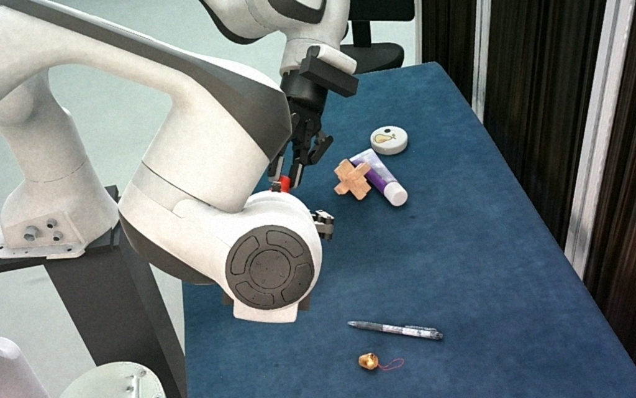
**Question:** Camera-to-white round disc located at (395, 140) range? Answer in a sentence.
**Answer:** The white round disc located at (395, 140) sits about 1.37 m away.

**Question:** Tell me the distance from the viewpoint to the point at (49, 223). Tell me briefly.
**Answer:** The camera is 1.21 m from the point at (49, 223).

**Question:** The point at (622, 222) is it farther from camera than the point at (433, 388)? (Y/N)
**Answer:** Y

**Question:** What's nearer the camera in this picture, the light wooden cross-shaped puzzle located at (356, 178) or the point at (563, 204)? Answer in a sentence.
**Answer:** The light wooden cross-shaped puzzle located at (356, 178) is the nearer one.

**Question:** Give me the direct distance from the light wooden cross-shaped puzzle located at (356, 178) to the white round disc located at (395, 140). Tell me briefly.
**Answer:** Around 0.17 m, point to point.

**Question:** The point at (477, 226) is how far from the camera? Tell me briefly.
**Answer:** 1.20 m from the camera.

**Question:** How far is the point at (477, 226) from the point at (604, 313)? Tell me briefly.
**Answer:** approx 0.46 m

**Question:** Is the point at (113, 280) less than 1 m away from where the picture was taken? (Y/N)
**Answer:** N

